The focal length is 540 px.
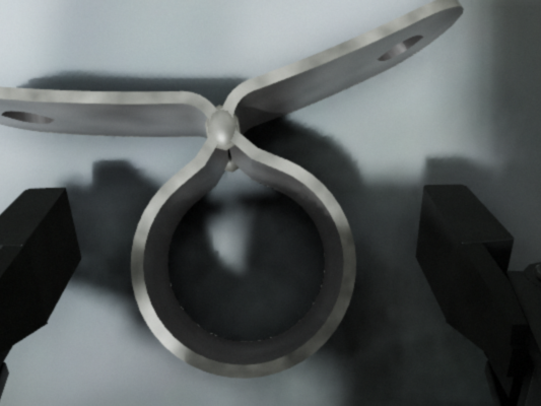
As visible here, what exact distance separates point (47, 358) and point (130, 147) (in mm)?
47

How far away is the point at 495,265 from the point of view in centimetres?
7.2

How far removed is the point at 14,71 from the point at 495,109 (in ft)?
0.34

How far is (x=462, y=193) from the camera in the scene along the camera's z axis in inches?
3.60

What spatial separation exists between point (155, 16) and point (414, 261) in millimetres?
77

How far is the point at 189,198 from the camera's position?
10.4 centimetres

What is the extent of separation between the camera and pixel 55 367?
11.0 cm

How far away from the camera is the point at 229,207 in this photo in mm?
114

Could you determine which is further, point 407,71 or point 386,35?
point 407,71

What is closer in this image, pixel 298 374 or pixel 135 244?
pixel 135 244

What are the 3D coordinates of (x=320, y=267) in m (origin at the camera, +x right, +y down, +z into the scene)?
(0.010, 0.014, 0.113)

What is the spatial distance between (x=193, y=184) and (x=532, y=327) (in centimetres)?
5.8

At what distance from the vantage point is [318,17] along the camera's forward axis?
11.9 centimetres

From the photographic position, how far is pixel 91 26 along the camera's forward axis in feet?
0.39

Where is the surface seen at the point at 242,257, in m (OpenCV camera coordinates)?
(-0.006, 0.011, 0.113)

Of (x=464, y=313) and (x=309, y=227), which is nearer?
(x=464, y=313)

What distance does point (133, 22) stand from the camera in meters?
0.12
